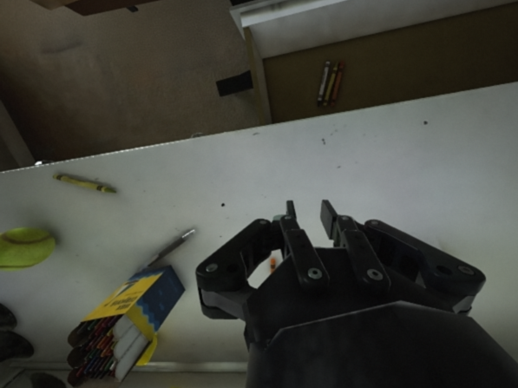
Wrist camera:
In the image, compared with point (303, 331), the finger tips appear higher.
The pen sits 243 millimeters from the gripper's fingertips.
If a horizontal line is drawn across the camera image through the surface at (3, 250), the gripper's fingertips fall above it.
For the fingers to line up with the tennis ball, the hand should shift 399 millimeters left.
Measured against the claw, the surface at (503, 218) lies right.
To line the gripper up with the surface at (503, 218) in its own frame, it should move 262 millimeters right and 32 millimeters down.
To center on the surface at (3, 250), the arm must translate left.
